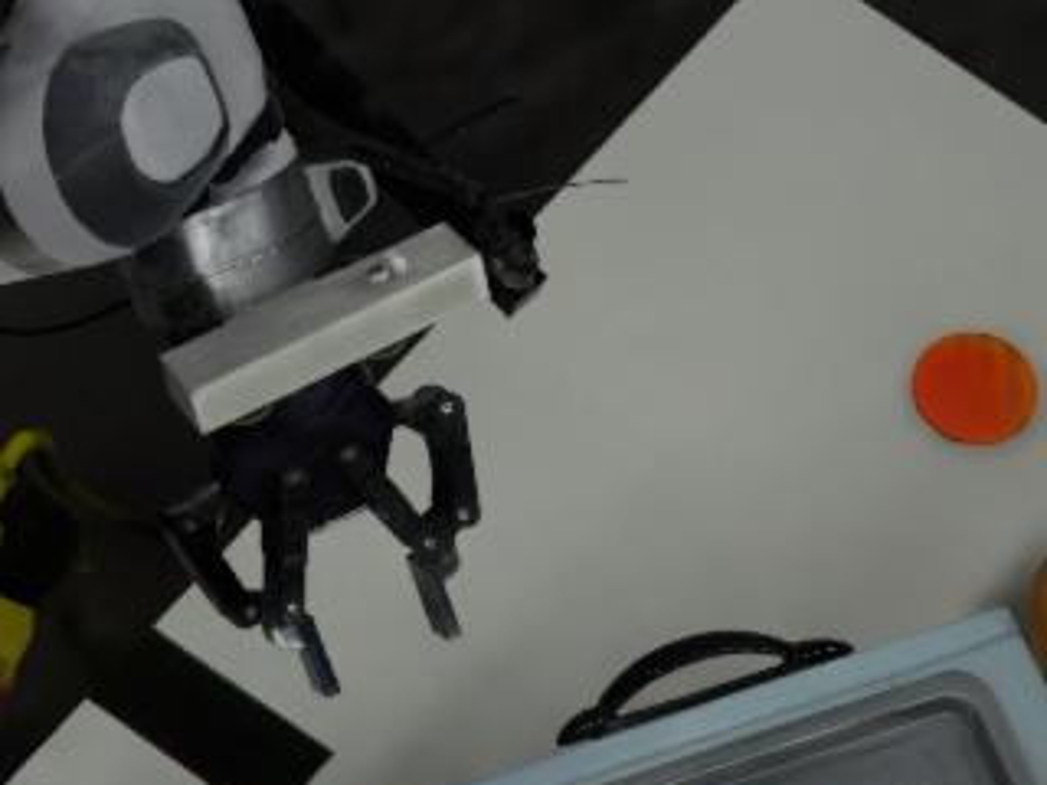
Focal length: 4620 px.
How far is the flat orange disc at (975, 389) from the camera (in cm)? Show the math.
True size ≈ 6.1 cm
Opposite edges: (913, 389), (1037, 389)
Size in the image = 1037 - 913 = 124 px
Distance from the camera = focal length * true size / size in the image = 4620 * 6.1 / 124 = 227.3 cm
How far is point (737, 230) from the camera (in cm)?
234.5
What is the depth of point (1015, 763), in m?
1.98
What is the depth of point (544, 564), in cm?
226.1
